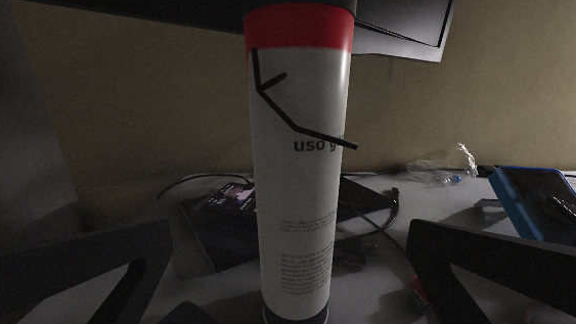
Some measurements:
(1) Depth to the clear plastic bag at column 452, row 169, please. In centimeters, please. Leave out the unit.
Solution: 41.1
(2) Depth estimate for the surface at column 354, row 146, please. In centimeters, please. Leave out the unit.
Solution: 8.1
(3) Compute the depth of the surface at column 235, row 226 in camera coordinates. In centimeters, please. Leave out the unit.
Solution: 26.5
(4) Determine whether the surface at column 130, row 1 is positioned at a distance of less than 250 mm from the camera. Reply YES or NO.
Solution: YES
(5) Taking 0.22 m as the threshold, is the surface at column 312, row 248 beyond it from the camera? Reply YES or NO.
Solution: NO
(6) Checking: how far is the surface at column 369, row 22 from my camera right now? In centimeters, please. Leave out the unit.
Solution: 22.9
